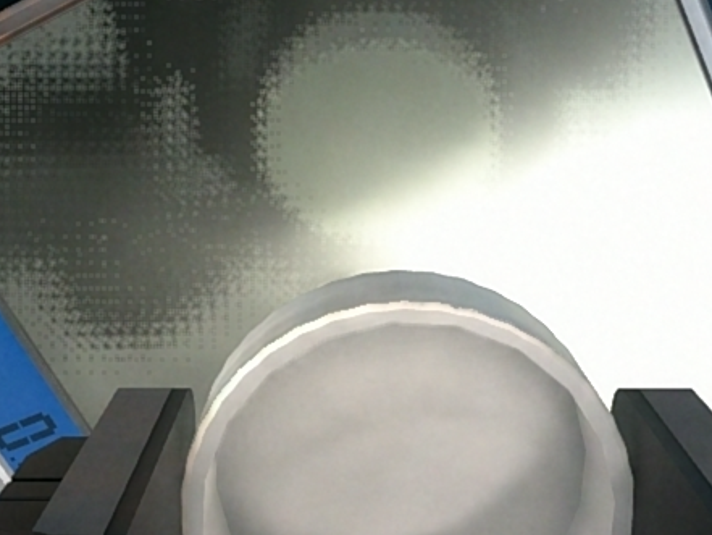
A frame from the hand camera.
> Checking: how far is the surface at x=302, y=133 from my camera right now in mm?
Around 167 mm.
> Give the depth of the surface at x=478, y=207 relative to the camera. Measure in mm.
Around 172 mm.
> i need the depth for the surface at x=239, y=526
Measure in mm.
Around 129 mm.
